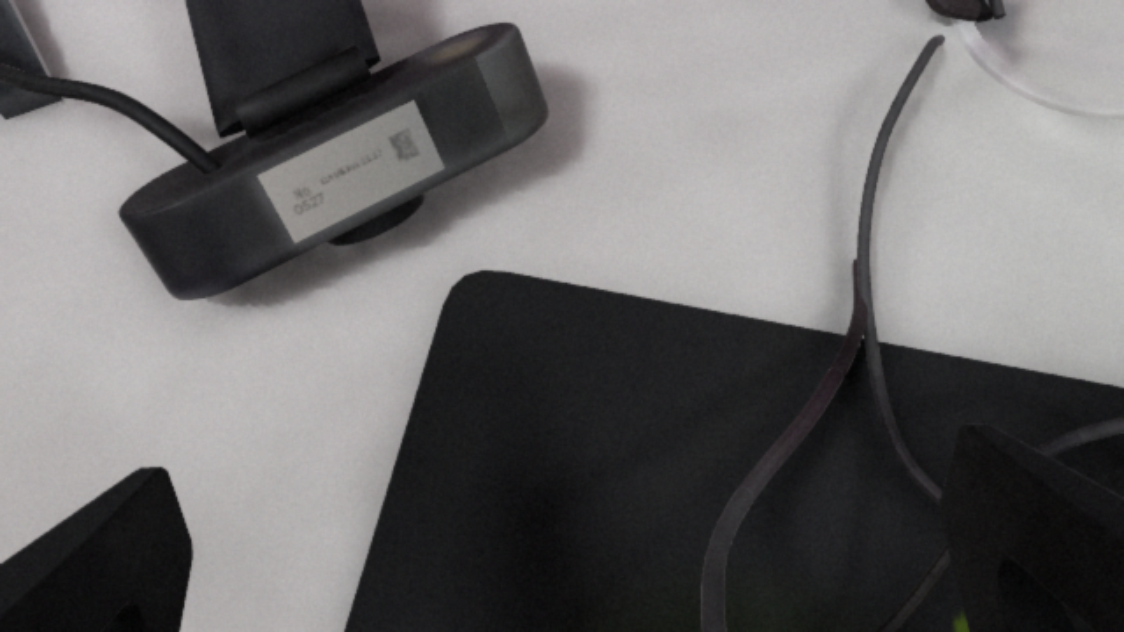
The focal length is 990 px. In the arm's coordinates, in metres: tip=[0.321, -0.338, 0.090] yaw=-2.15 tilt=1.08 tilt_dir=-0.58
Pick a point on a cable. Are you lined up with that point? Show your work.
Cable: at (917, 71)
Spot straight below the gripper: (565, 616)
Gap right in the image ≈ 0.087 m
Gap up in the image ≈ 0.118 m
Image right, in the arm's axes = (cos(yaw), sin(yaw)) = (cos(-2.15), sin(-2.15)) = (-0.547, -0.837)
Image up, in the arm's axes = (-sin(yaw), cos(yaw)) = (0.837, -0.547)
Move = gap right · image right + gap up · image up = 0.087 · (-0.547, -0.837) + 0.118 · (0.837, -0.547) = (0.051, -0.137) m
Goal = tip + move = (0.321, -0.338) + (0.051, -0.137) = (0.372, -0.475) m
Distance to move = √(0.051² + (-0.137)²) = 0.146 m
Lined up (within 0.02 m)? 0.146 ≥ 0.02, so no
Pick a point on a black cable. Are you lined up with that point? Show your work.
Black cable: at (180, 137)
Spot straight below the gripper: (565, 616)
Gap right in the image ≈ -0.072 m
Gap up in the image ≈ 0.089 m
Image right, in the arm's axes = (cos(yaw), sin(yaw)) = (cos(-2.15), sin(-2.15)) = (-0.547, -0.837)
Image up, in the arm's axes = (-sin(yaw), cos(yaw)) = (0.837, -0.547)
Move = gap right · image right + gap up · image up = -0.072 · (-0.547, -0.837) + 0.089 · (0.837, -0.547) = (0.114, 0.012) m
Goal = tip + move = (0.321, -0.338) + (0.114, 0.012) = (0.435, -0.326) m
Distance to move = √(0.114² + 0.012²) = 0.115 m
Lined up (within 0.02 m)? 0.115 ≥ 0.02, so no
